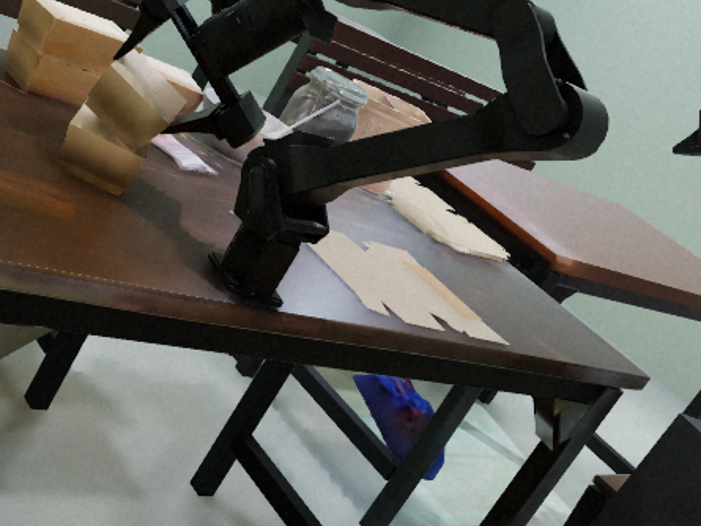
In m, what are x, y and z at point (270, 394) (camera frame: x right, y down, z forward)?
(-0.148, 0.239, 1.973)

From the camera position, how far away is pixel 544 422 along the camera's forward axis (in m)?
1.56

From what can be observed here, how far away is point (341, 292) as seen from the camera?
1.18 meters

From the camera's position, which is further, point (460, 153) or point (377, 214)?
point (377, 214)

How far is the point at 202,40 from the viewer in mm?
1021

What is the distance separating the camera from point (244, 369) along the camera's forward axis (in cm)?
256.4

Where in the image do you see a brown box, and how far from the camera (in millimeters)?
(65,32), 1165 millimeters

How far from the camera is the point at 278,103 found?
267.6 centimetres

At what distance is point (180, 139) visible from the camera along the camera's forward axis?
137.5 cm

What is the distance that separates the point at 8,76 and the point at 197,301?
17.78 inches

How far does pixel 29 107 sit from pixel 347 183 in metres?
0.41

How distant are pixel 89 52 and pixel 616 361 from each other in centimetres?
84.3

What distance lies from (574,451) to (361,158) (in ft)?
2.58

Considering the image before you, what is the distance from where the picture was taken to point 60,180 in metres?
1.02

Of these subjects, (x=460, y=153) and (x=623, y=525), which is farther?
(x=623, y=525)

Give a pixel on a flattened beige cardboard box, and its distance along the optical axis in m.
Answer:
(397,277), 1.341 m

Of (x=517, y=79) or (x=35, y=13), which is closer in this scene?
(x=517, y=79)

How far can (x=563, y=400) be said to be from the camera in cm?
151.3

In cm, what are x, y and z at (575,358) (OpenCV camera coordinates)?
(28.6, 12.2, 146.8)
